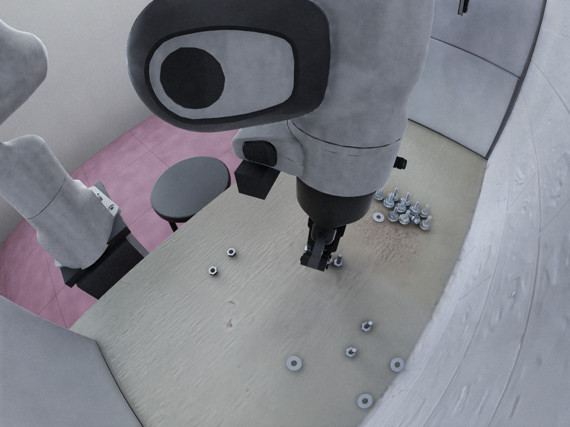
Question: Taking the point at (265,295) as the reference, how far behind it is the point at (432,210) in depth?
Answer: Approximately 2.7in

Question: Given the point at (295,184) and the point at (445,237), return the one farther from the camera.
Answer: The point at (295,184)

Question: How distant is the point at (518,131) from the point at (432,210)?
Answer: Approximately 9.1in

Question: Camera distance of the point at (447,261)?
Answer: Approximately 13.4in

